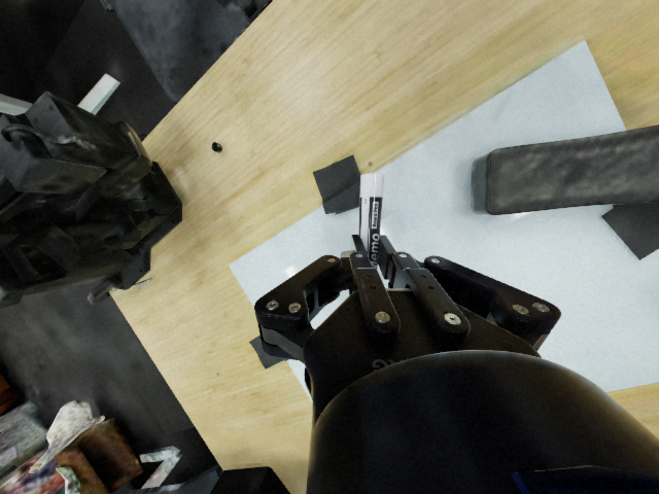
Operator: How far is the marker at (x=371, y=236) from where the picture was taken? Answer in mm. Reply in plain English.
Robot: Around 154 mm.
Operator: What's the range from the camera to the black tape at (x=332, y=186)? Answer in mm. Reply in plain English.
Robot: About 216 mm from the camera.
Operator: Can you tell how far the dark grey eraser at (x=636, y=178) is from the camera? Answer in mm. Reply in plain English.
Robot: It's about 135 mm away.
Operator: Give me the depth of the spot at pixel (x=630, y=228). Answer in mm. Reply in plain English.
Robot: Somewhere near 162 mm.
Operator: Find the distance between the dark grey eraser at (x=636, y=178) and the black tape at (x=332, y=186). Answer in mm. Reply in plain English.
Robot: Roughly 226 mm.
Operator: Estimate the distance between the camera and the spot at pixel (x=105, y=137). Answer in mm. Reply in plain English.
Robot: It's 162 mm away.
Operator: Which of the spot at pixel (x=91, y=247) and the spot at pixel (x=545, y=219) is the camera farther from? Reply in plain English.
Robot: Looks like the spot at pixel (x=91, y=247).
Operator: Tell which is farther away: the spot at pixel (x=126, y=210) or the spot at pixel (x=320, y=267). Reply in plain English.
Robot: The spot at pixel (x=126, y=210) is deeper.
